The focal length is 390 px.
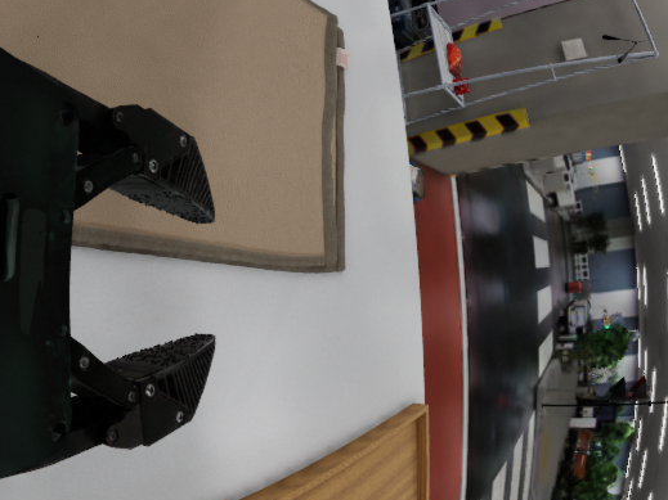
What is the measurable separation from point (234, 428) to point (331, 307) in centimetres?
16.4

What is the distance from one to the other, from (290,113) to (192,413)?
304 mm

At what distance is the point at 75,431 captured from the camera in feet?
0.28

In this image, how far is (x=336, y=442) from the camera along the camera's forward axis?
39.1cm

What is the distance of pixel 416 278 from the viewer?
56.1cm

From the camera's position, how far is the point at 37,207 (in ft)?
0.20

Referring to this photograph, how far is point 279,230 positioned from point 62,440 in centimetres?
28.9

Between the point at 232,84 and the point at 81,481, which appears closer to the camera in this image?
the point at 81,481

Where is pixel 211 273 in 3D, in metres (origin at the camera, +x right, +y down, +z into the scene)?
(-0.097, 0.019, 0.297)

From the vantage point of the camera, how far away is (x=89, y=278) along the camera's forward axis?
0.719 feet

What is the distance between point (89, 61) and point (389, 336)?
1.449 ft

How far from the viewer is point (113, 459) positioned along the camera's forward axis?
8.33 inches

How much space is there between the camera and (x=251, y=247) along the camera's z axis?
321mm

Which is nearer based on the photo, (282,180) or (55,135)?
(55,135)

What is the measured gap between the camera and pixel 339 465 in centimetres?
35.3

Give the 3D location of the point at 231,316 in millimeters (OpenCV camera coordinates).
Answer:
(-84, 55, 307)

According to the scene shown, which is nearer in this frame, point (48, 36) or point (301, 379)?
point (48, 36)
